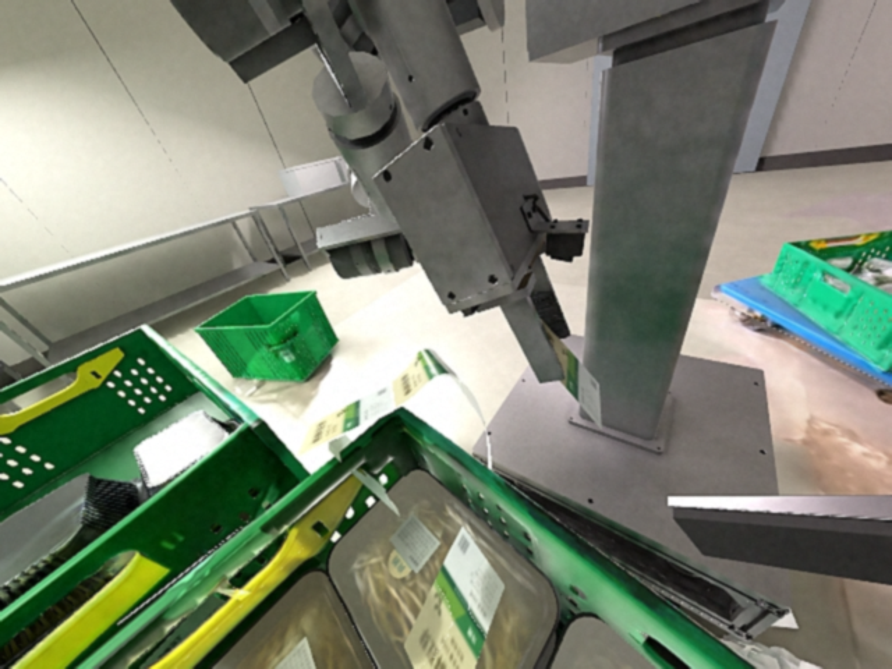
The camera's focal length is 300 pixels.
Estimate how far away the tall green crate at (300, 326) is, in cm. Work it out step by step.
Physical size ≈ 72.1 cm
Opposite edges: (225, 368), (322, 308)
Apparent size = √((322 − 225)² + (368 − 308)²) = 114 px
Depth = focal length × physical size ÷ apparent size = 300 × 72.1 ÷ 114 = 189.7 cm
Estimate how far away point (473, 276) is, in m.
0.16
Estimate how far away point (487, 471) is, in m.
0.23
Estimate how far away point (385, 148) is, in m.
0.26
